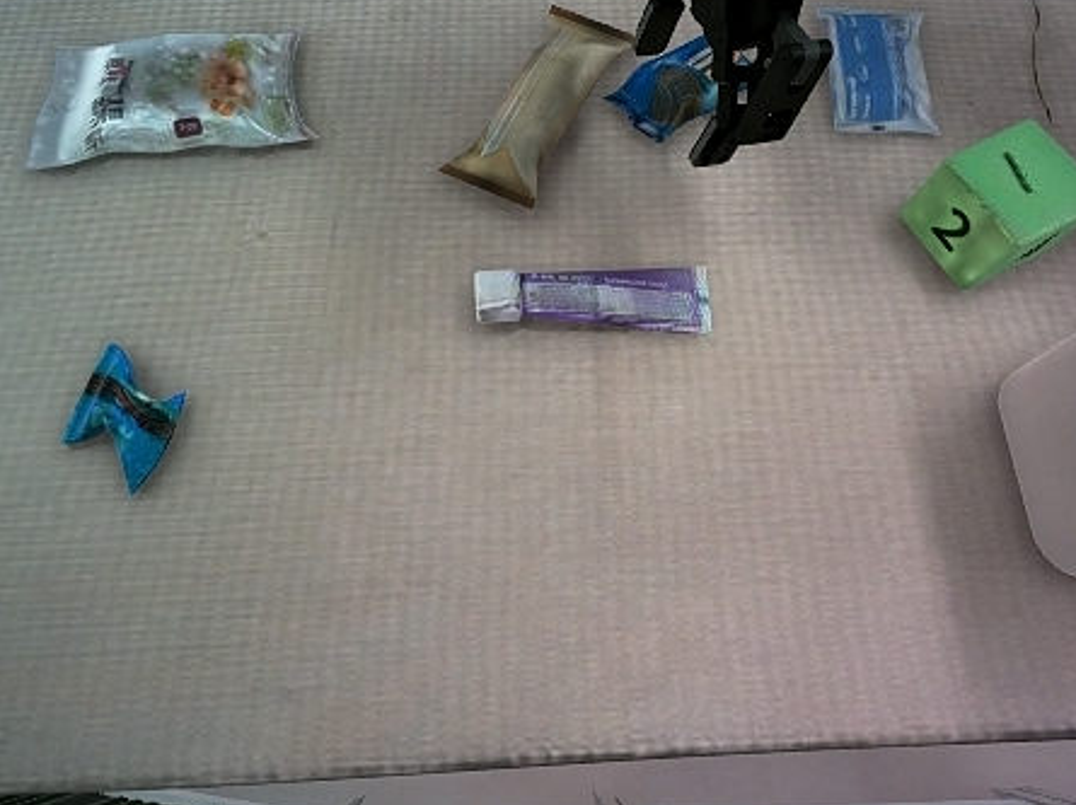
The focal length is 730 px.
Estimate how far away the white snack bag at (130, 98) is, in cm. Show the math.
Real size ≈ 19.4 cm
Edges: (41, 108), (291, 82)
Size in pixels = √((291 - 41)² + (108 - 82)²) = 251 px
Depth = focal length · real size / size in pixels = 730 · 19.4 / 251 = 56.4 cm
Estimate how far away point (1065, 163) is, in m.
0.462
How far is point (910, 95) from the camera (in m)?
0.549
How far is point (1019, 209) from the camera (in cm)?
44.9
